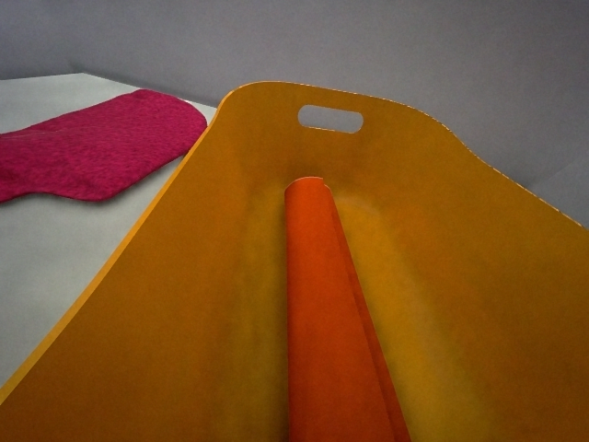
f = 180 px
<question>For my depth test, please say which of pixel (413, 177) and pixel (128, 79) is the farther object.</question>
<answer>pixel (128, 79)</answer>
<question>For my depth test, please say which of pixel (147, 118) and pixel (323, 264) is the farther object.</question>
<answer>pixel (147, 118)</answer>
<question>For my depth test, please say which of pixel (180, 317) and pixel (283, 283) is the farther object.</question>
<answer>pixel (283, 283)</answer>
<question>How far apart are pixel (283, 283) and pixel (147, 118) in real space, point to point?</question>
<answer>about 38.6 cm</answer>
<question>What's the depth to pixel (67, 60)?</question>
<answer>about 48.6 cm</answer>
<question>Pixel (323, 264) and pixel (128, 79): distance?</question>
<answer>about 71.4 cm</answer>
